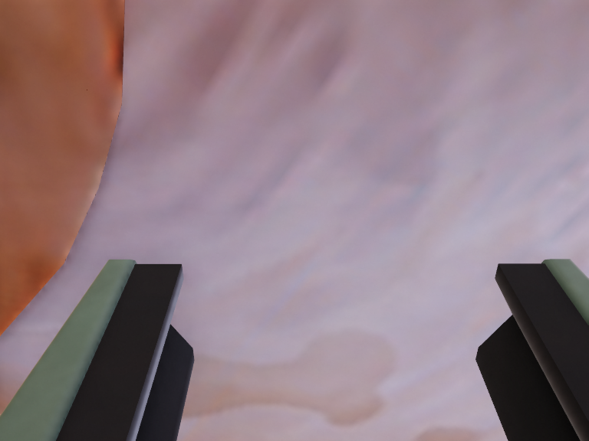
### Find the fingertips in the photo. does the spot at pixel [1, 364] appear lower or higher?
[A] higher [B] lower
B

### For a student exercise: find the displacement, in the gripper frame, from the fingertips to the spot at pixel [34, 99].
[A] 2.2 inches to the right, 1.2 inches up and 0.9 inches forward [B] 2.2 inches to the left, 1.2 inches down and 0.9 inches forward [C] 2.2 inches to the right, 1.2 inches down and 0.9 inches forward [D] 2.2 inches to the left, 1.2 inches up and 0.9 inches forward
D

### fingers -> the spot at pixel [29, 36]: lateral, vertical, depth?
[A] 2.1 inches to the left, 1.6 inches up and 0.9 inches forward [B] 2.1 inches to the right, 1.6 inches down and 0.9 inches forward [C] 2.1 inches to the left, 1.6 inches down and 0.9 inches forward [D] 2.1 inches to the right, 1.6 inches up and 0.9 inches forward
A

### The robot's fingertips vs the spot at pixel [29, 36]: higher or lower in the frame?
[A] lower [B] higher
A

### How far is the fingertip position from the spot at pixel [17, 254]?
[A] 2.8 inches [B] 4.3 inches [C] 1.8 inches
A

